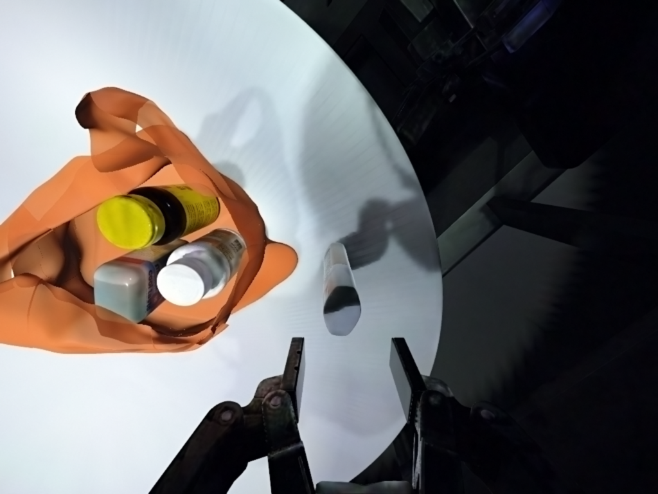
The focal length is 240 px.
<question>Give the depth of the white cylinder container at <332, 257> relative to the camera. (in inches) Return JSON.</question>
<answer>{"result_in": 9.6}</answer>
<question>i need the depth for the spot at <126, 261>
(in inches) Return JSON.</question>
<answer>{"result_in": 8.4}</answer>
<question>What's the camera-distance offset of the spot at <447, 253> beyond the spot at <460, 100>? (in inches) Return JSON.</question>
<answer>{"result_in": 14.3}</answer>
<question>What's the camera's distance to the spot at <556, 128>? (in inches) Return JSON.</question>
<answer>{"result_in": 10.9}</answer>
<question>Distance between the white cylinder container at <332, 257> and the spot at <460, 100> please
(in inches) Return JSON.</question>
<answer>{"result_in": 48.1}</answer>
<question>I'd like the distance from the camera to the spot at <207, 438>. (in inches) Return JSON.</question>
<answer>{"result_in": 3.3}</answer>
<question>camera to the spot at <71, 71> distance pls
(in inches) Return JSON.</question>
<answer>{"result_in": 9.3}</answer>
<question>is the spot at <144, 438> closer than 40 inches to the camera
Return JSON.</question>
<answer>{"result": true}</answer>
